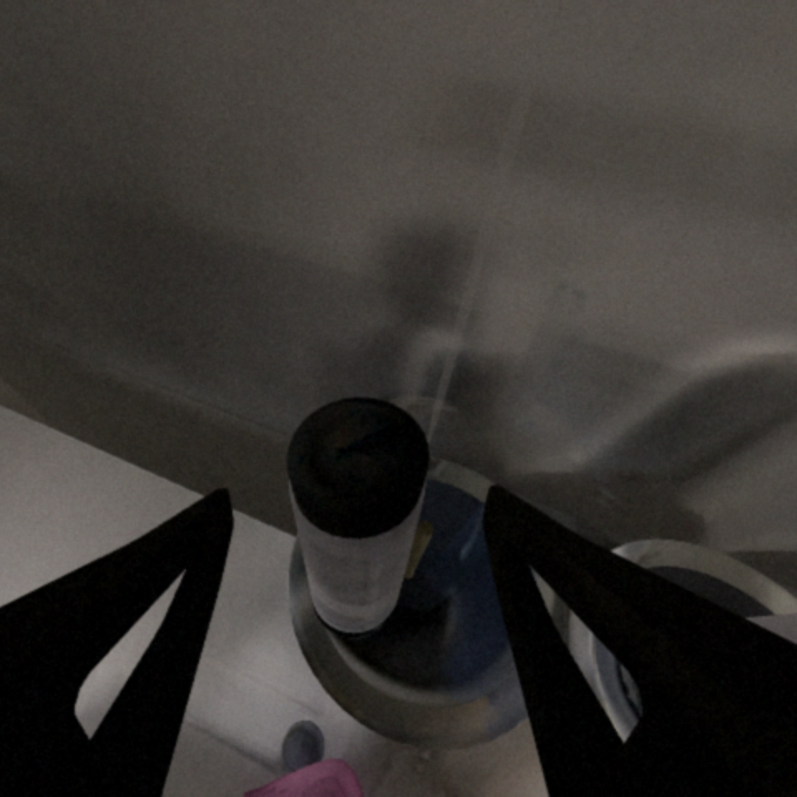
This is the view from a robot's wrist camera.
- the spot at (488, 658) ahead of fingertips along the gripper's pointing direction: 2 cm
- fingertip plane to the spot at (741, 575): 5 cm
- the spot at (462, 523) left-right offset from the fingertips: Right: 6 cm
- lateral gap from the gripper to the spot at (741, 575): Right: 20 cm
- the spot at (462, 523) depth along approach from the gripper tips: 8 cm
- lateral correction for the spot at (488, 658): Right
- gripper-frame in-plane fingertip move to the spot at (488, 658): Right: 6 cm and down: 11 cm
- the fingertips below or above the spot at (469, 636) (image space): Above
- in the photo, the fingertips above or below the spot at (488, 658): Above
